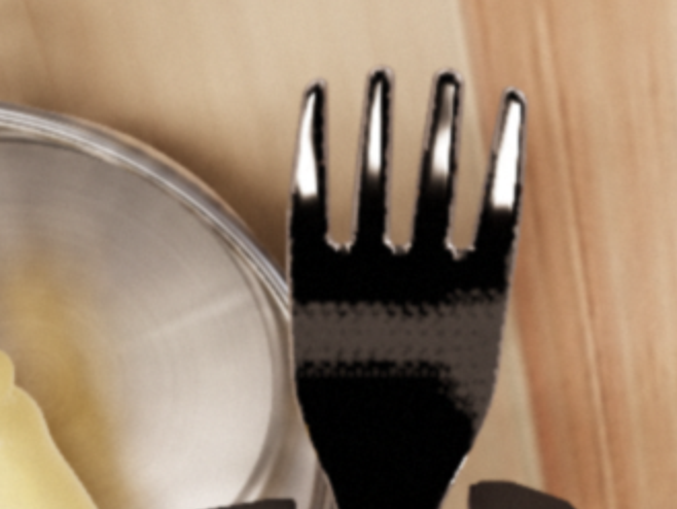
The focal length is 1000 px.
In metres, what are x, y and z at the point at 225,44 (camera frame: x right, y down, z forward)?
(-0.016, -0.030, 0.146)

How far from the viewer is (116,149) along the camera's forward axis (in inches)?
4.66

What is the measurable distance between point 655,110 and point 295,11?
0.055 meters

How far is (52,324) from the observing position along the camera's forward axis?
0.510ft

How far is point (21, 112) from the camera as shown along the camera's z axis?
11.7 cm

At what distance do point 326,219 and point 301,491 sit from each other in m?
0.054

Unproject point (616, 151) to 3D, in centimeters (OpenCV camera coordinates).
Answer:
(4.2, -1.5, 15.3)

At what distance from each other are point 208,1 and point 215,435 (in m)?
0.067

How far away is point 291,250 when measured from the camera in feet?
0.369

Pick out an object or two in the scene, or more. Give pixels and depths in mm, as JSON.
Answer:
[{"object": "fork", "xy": [404, 427], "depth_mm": 114}]

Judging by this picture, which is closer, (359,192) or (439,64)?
(359,192)

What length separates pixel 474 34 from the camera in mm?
147

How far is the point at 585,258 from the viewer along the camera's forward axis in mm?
158

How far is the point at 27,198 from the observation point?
149 mm

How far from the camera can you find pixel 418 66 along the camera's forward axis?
0.486 ft
